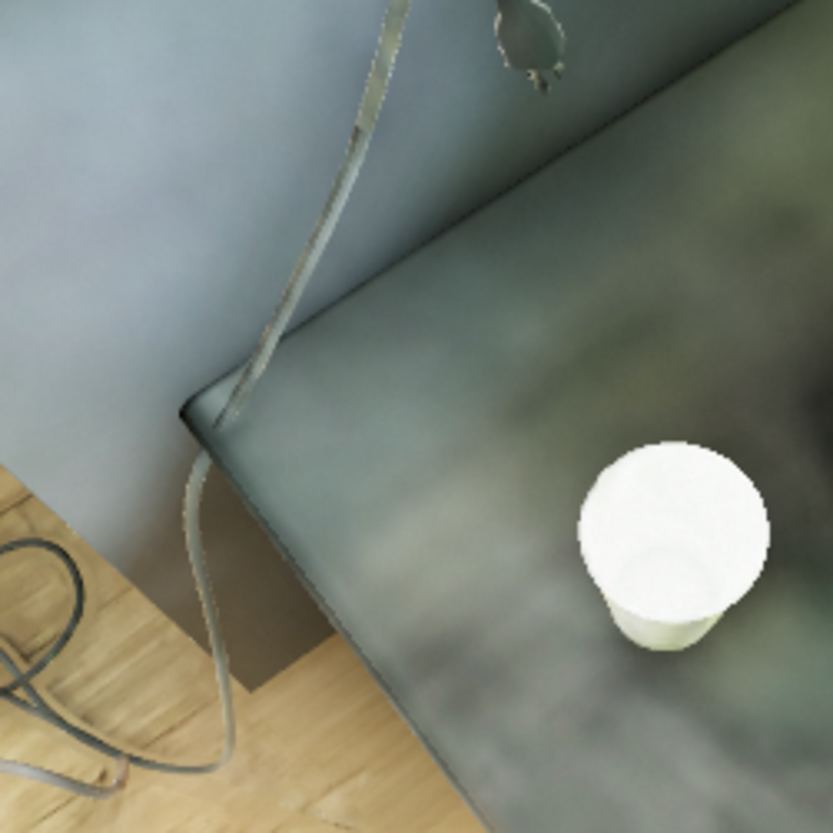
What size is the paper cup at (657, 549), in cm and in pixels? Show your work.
Actual size: about 9.1 cm
Opposite edges: (607, 600), (739, 468)
Size in the image = sqrt((739 - 607)^2 + (600 - 468)^2) = 187 px
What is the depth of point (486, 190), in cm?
86.6
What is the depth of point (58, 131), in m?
0.601
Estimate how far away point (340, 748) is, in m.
1.302
